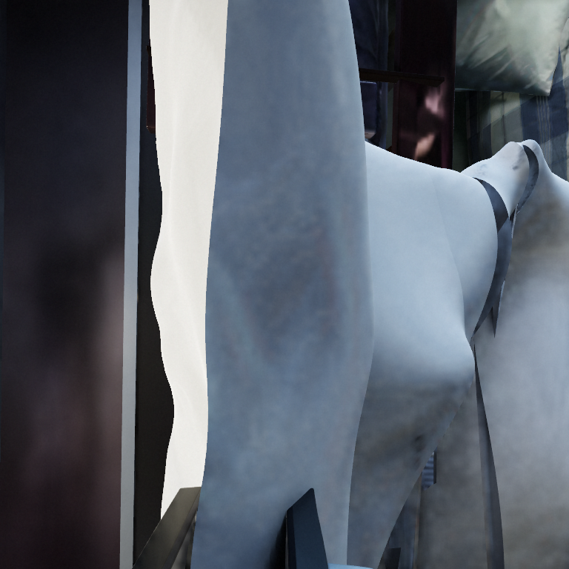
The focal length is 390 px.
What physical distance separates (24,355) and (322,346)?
174.2 centimetres

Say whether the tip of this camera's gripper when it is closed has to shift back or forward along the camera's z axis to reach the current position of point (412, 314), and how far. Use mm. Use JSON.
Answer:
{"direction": "forward", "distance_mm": 102}

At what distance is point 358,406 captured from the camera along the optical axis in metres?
0.128

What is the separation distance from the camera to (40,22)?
149.6 cm

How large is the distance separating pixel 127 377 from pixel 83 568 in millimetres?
767

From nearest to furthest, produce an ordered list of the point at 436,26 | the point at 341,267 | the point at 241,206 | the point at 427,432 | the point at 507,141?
1. the point at 241,206
2. the point at 341,267
3. the point at 427,432
4. the point at 436,26
5. the point at 507,141

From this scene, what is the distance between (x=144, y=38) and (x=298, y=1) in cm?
184.3

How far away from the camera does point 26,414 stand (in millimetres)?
1499

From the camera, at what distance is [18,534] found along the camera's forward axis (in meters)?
1.498

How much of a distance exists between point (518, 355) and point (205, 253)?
386 millimetres

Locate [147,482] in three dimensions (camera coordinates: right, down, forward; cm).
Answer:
(-54.9, 79.2, 156.8)

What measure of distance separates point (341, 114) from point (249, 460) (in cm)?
7.1

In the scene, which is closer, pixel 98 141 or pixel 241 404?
pixel 241 404

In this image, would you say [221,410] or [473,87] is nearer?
[221,410]

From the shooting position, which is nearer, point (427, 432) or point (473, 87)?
point (427, 432)

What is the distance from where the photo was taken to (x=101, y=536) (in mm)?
1544

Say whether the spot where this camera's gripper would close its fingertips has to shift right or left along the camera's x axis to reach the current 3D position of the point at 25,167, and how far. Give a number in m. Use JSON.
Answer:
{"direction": "left", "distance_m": 0.976}

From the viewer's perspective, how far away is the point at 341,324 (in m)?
0.102

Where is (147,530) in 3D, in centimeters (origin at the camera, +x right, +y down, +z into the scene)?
(-54.7, 98.6, 157.0)

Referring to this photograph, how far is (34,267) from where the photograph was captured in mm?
1499

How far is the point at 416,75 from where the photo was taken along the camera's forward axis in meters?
0.501

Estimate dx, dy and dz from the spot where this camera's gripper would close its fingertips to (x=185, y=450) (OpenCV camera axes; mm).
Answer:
(-32, 10, 67)

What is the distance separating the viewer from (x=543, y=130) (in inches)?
48.39

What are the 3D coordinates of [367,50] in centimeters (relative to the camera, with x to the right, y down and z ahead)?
(11.1, -31.4, 52.5)

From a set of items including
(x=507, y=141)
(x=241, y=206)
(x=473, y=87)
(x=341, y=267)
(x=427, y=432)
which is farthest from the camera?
(x=473, y=87)

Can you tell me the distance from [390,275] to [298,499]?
130mm

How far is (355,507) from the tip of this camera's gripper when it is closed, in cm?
11.4
